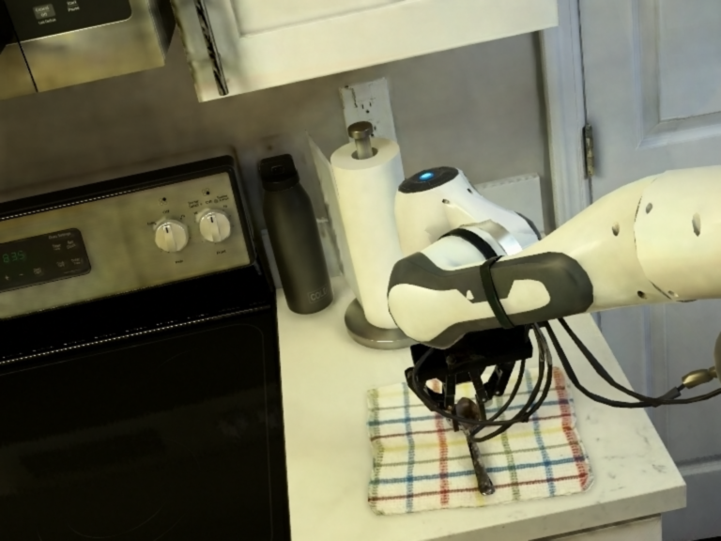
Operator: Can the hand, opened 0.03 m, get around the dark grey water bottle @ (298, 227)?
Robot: No
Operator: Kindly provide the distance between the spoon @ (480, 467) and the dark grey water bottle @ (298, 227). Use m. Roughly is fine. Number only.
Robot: 0.5
